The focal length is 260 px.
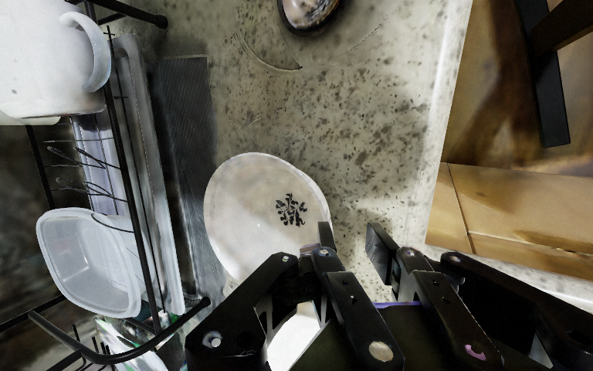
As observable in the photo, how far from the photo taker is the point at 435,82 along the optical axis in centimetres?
20.7

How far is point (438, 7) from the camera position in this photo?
7.68 inches

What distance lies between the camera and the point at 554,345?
77mm

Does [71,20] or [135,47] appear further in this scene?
[135,47]

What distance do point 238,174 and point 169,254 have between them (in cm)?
16.9

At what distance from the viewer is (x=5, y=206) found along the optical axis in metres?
0.409

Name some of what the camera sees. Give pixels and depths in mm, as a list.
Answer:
- dish rack [131,168]: 366 mm

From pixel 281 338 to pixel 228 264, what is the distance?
0.464 ft

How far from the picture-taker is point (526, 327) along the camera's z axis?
97mm

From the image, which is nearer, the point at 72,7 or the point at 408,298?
the point at 408,298

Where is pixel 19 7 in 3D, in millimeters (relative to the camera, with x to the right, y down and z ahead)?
(-231, -149, 214)

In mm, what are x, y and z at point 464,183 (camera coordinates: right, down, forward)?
(406, -5, 619)

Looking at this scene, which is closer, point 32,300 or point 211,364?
point 211,364

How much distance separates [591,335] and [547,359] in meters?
0.014

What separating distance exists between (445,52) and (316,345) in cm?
22.5

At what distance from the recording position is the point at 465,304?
120 mm

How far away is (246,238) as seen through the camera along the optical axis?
0.302 metres

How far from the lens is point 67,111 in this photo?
0.834ft
